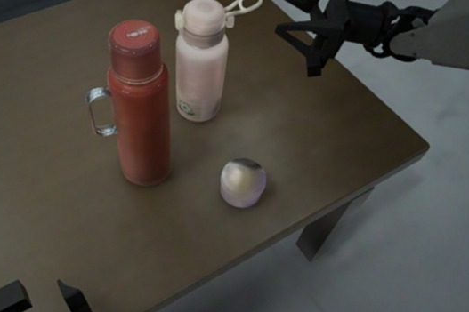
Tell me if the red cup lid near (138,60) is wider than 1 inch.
yes
